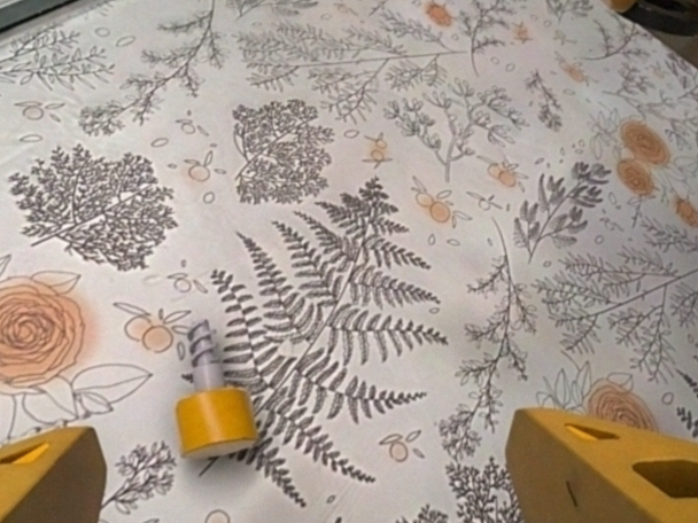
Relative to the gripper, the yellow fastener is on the left.
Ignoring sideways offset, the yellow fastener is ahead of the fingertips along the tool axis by 51 millimetres.
